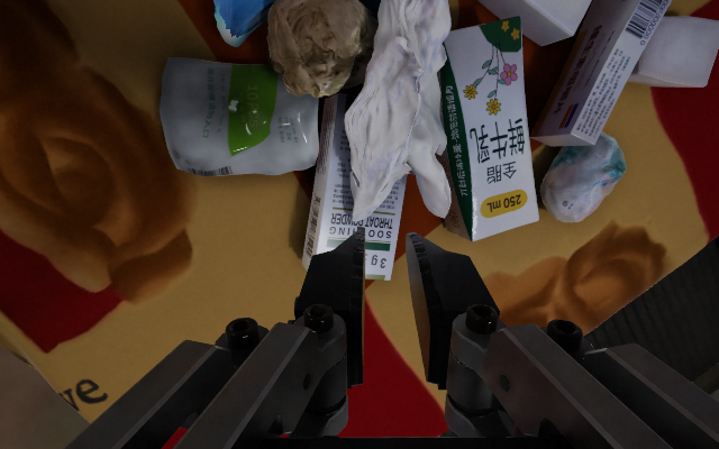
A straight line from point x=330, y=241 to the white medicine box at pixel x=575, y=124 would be sixteen centimetres long.
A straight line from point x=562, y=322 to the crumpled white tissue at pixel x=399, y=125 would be fourteen centimetres long.
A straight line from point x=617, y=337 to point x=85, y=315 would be one hundred twenty-three centimetres long.
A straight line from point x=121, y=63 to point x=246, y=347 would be twenty-one centimetres long.
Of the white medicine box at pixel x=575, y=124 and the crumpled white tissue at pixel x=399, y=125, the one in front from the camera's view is the crumpled white tissue.
